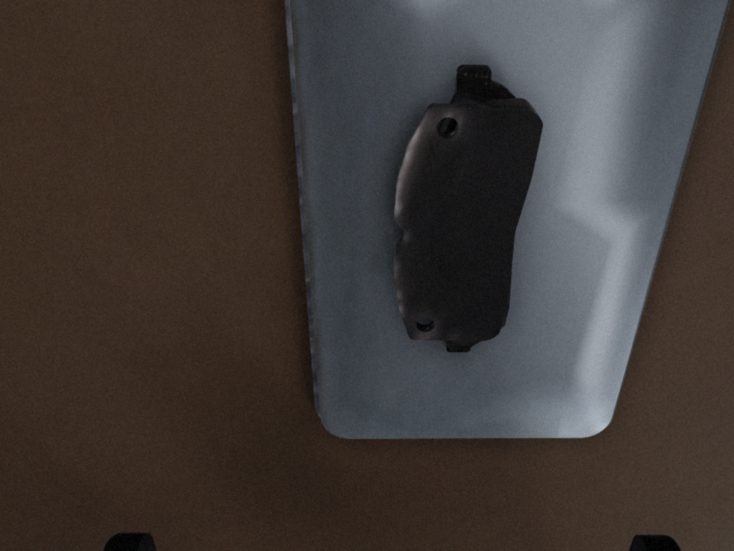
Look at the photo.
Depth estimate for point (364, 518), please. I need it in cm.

Approx. 35.9 cm

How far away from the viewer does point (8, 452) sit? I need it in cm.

Approx. 33.1 cm

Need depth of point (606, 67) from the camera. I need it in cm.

Approx. 20.4 cm

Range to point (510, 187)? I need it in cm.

Approx. 20.0 cm

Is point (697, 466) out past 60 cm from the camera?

No

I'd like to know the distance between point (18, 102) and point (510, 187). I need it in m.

Approx. 0.177 m

